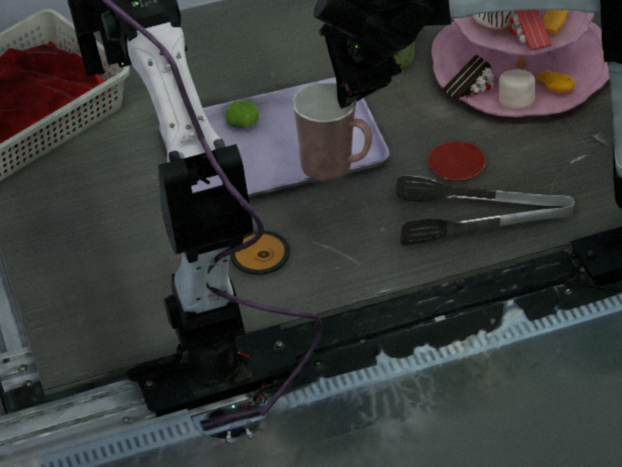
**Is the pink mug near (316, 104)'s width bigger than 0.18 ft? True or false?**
True

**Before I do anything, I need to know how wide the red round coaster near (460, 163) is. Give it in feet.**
The width of the red round coaster near (460, 163) is 0.3 ft.

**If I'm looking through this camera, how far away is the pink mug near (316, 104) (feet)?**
The pink mug near (316, 104) sits 8.2 ft from the camera.

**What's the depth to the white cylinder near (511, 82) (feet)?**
The white cylinder near (511, 82) sits 8.8 ft from the camera.

